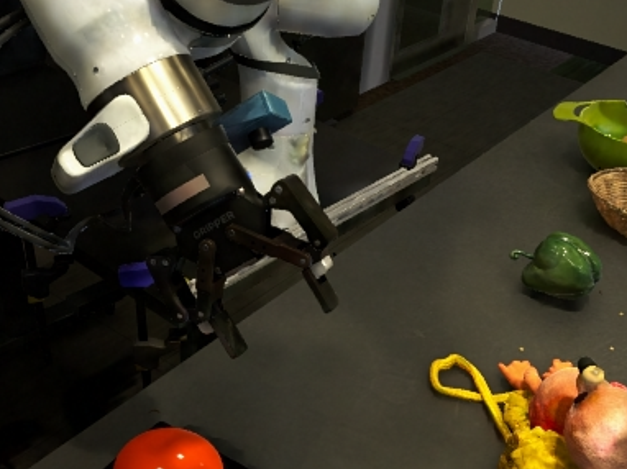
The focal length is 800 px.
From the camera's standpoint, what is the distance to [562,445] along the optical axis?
70.2 cm

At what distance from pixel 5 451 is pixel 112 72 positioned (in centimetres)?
159.9

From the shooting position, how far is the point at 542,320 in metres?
0.97

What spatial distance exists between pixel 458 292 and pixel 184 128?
1.710 ft

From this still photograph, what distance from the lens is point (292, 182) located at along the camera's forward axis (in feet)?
1.95

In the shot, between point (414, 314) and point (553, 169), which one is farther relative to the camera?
point (553, 169)

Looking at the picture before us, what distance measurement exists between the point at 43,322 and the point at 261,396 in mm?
577

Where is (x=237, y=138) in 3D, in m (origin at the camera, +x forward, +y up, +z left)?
(0.677, 0.077, 0.062)

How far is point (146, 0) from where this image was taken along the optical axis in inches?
23.44

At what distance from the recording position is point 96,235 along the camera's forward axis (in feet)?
3.96

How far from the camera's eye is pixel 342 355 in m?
0.89

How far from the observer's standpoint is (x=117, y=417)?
2.603ft

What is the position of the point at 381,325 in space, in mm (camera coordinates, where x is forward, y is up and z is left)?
(943, -108, -81)

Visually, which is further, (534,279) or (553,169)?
(553,169)

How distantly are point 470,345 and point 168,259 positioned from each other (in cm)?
42.6

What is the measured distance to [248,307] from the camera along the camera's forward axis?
96.95 inches
